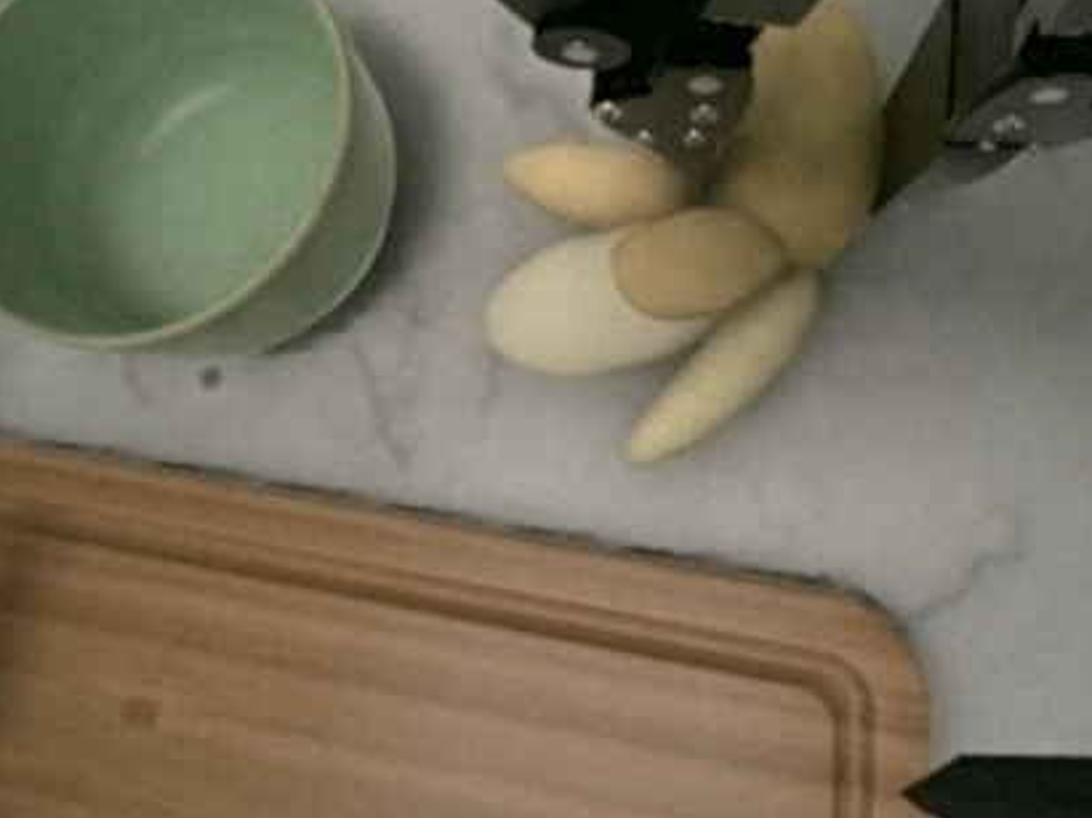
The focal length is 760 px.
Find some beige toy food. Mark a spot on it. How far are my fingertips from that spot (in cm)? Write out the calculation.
Where the fingertips would meet: at (788, 166), depth ≈ 20.2 cm
Beige toy food: at (760, 206), depth ≈ 18.0 cm
Ahead = object depth - fingertip depth = 18.0 - 20.2 = -2.2 cm
Right of the fingertips ≈ -1.1 cm
Down from the fingertips ≈ 1.5 cm
Distance = √(ahead² + right² + down²) = √((-2.2)² + (-1.1)² + 1.5²) = 2.9 cm
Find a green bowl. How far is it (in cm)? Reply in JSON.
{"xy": [214, 227], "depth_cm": 24.1}
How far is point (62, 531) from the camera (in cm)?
22.0
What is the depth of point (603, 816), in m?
0.189
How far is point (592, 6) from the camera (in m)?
0.101
